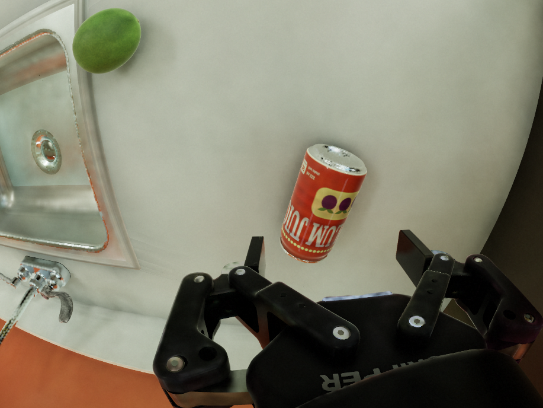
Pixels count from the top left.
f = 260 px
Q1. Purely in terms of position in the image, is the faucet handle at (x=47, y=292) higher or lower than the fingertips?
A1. Lower

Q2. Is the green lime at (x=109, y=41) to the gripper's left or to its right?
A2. Left

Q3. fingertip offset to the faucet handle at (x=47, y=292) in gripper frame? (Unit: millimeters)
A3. Left 412 millimeters, then down 151 millimeters, then forward 75 millimeters

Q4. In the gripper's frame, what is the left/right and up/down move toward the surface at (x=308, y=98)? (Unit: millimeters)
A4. Left 8 millimeters, then up 95 millimeters

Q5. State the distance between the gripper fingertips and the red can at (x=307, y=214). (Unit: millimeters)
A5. 56 millimeters

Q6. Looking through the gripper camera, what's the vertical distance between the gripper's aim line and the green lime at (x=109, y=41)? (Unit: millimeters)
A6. Up 147 millimeters

